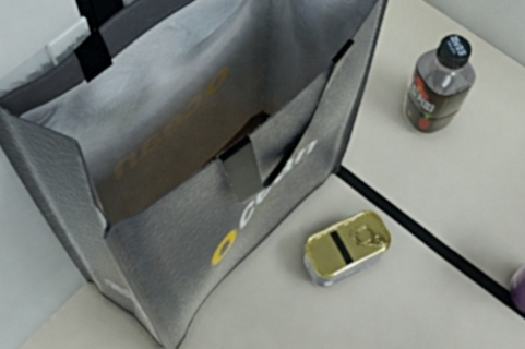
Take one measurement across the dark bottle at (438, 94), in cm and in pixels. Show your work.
Physical span ~ 7.4 cm
Edges: (409, 81), (462, 105)
Span in pixels = sqrt((462 - 409)**2 + (105 - 81)**2) = 58 px
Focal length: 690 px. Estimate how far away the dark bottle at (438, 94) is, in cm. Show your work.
Depth = focal length * physical span / span in pixels = 690 * 7.4 / 58 = 88.0 cm
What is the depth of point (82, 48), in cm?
48.3
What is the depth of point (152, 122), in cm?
63.5
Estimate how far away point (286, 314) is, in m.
0.79
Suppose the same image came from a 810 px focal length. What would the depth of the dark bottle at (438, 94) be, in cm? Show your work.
Depth = focal length * physical span / span in pixels = 810 * 7.4 / 58 = 103.3 cm
